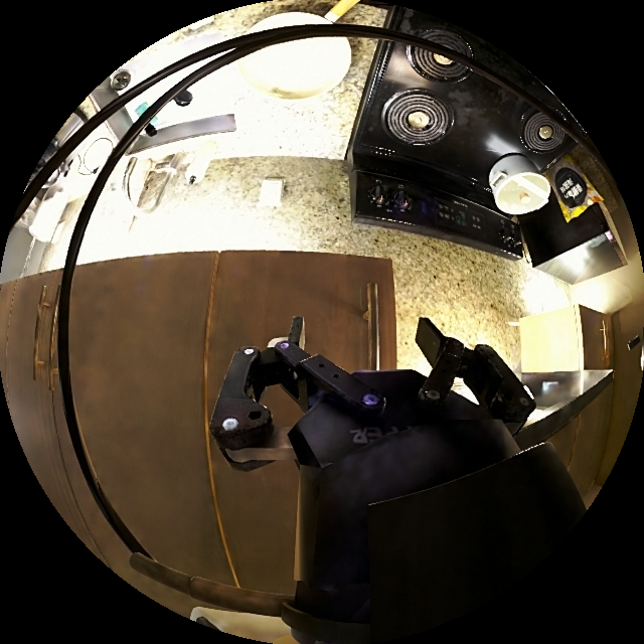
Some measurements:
Which direction along each gripper axis, and how far, to get the fingertips on the point at [193, 254] (centimetres)? Round it. Count right and up and forward as positive. Answer: -22, 4, 14
Which direction along each gripper axis, and how far, to get the fingertips on the point at [211, 262] (centimetres)? Round it. Use signs: + is right and up and forward. Answer: -18, 3, 13
Robot self-check: advance 25 cm in gripper direction; still short of the point at [245, 291]? Reply YES or NO. Answer: NO
Whether the point at [245, 291] is to the gripper's right. Reply YES or NO. Answer: NO
